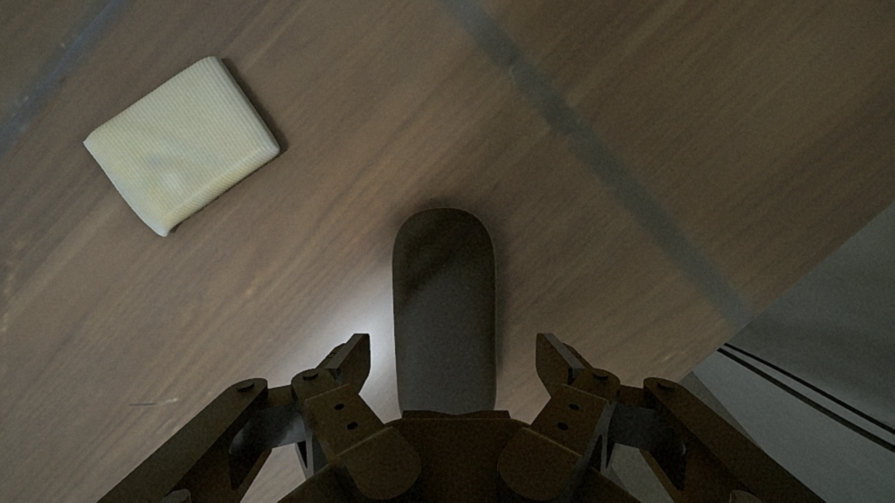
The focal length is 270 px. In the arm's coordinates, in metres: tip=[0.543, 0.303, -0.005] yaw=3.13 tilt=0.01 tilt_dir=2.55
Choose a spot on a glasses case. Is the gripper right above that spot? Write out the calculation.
Glasses case: pixel (446, 260)
Going straight down, the gripper lands at: (451, 327)
Gap right in the picture ≈ -0.003 m
Gap up in the picture ≈ 0.042 m
Picture right, in the arm's axes = (cos(yaw), sin(yaw)) = (cos(3.13), sin(3.13)) = (-1.000, 0.012)
Picture up, in the arm's axes = (-sin(yaw), cos(yaw)) = (-0.012, -1.000)
Move = gap right * picture right + gap up * picture up = -0.003 * (-1.000, 0.012) + 0.042 * (-0.012, -1.000) = (0.002, -0.042) m
Target = tip + move = (0.543, 0.303) + (0.002, -0.042) = (0.545, 0.261) m
Length of the move = sqrt(0.002^2 + (-0.042)^2) = 0.042 m
Lined up (within 0.02 m)? 0.042 >= 0.02, so no
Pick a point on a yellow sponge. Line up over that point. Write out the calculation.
Yellow sponge: pixel (192, 139)
Going straight down, the gripper lands at: (451, 327)
Gap right in the picture ≈ -0.168 m
Gap up in the picture ≈ 0.121 m
Picture right, in the arm's axes = (cos(yaw), sin(yaw)) = (cos(3.13), sin(3.13)) = (-1.000, 0.012)
Picture up, in the arm's axes = (-sin(yaw), cos(yaw)) = (-0.012, -1.000)
Move = gap right * picture right + gap up * picture up = -0.168 * (-1.000, 0.012) + 0.121 * (-0.012, -1.000) = (0.167, -0.123) m
Target = tip + move = (0.543, 0.303) + (0.167, -0.123) = (0.710, 0.180) m
Length of the move = sqrt(0.167^2 + (-0.123)^2) = 0.207 m
Lined up before the move (within 0.02 m)? 0.207 >= 0.02, so no
